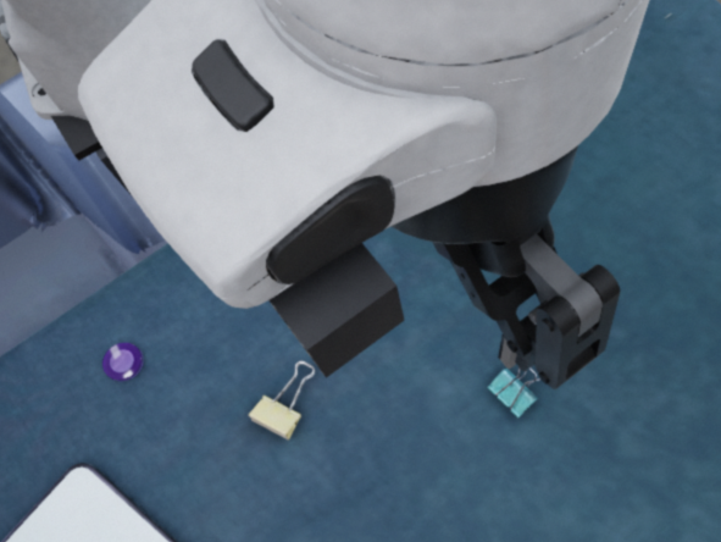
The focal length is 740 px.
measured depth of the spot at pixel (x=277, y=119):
6.0 inches
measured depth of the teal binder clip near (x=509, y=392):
20.8 inches
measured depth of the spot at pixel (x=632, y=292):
21.9 inches
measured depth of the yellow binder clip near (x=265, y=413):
21.4 inches
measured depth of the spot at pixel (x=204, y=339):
22.9 inches
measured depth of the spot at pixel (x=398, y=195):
6.3 inches
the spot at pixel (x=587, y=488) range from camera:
19.9 inches
